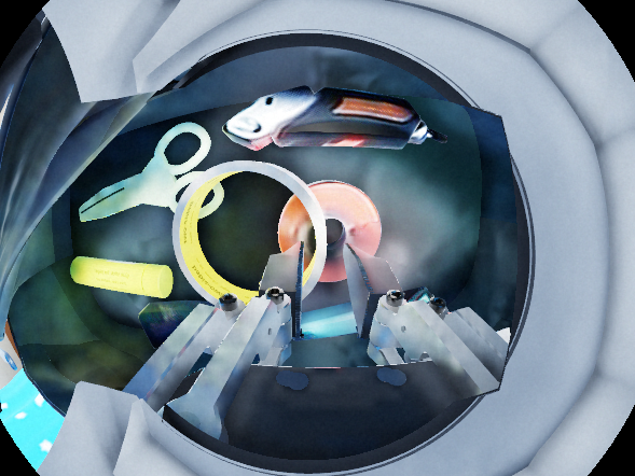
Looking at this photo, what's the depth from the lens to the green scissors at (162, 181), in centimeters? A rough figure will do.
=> Somewhere near 15 centimeters.
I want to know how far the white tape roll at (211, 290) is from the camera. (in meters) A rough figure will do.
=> The depth is 0.15 meters.
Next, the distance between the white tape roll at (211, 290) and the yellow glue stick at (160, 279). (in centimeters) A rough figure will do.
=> Somewhere around 4 centimeters.
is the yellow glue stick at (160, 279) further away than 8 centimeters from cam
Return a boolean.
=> True
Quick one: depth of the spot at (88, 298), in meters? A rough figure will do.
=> The camera is 0.16 meters from the spot at (88, 298).
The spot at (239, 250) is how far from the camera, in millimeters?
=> I'd estimate 172 millimeters.
